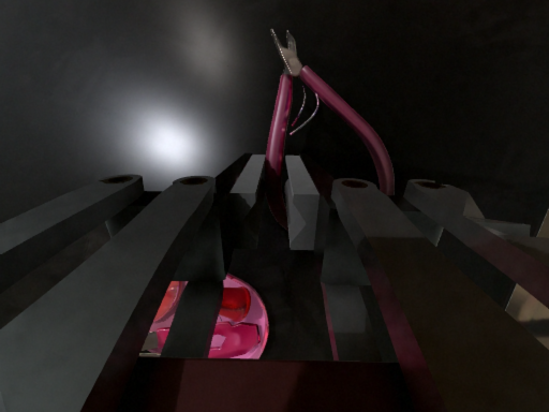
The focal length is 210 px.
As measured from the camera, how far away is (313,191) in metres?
0.063

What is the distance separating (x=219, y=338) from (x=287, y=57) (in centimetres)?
17.7

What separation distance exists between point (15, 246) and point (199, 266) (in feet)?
0.109

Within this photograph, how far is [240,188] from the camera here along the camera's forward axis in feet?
0.211

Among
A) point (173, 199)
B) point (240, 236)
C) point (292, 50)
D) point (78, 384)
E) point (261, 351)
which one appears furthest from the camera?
point (261, 351)

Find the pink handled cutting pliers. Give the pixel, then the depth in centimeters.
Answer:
(388, 180), 11.4 centimeters

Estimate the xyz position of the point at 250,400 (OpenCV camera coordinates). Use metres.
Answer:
(-0.002, 0.015, 0.016)

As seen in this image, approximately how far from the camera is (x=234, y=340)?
136 millimetres

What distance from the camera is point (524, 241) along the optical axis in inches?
1.10

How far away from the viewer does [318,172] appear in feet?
0.263

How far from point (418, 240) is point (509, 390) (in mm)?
17

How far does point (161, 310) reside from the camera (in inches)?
5.45

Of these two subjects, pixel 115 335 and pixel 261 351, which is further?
pixel 261 351

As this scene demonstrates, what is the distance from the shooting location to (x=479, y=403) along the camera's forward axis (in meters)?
0.012

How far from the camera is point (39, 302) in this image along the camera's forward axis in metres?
0.018

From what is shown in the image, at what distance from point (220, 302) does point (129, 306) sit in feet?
0.130

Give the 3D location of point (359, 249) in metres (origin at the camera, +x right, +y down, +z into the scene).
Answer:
(0.013, 0.006, 0.031)

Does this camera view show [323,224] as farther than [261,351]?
No
